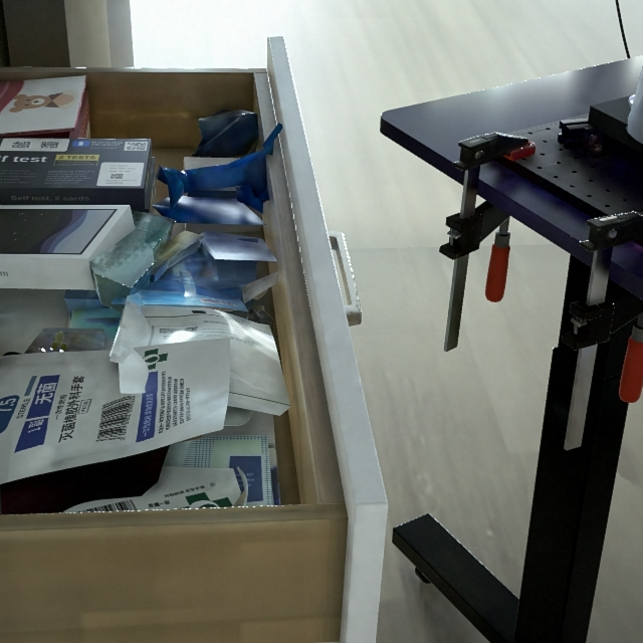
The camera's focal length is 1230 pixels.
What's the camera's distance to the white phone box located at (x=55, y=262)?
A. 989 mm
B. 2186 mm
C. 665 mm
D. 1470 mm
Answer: A. 989 mm
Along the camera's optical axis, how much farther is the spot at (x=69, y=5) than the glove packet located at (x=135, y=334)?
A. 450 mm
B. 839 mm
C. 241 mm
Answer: A. 450 mm
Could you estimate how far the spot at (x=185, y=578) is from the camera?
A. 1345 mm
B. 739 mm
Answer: B. 739 mm
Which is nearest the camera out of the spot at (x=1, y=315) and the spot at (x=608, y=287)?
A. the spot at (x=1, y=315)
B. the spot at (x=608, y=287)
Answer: A. the spot at (x=1, y=315)
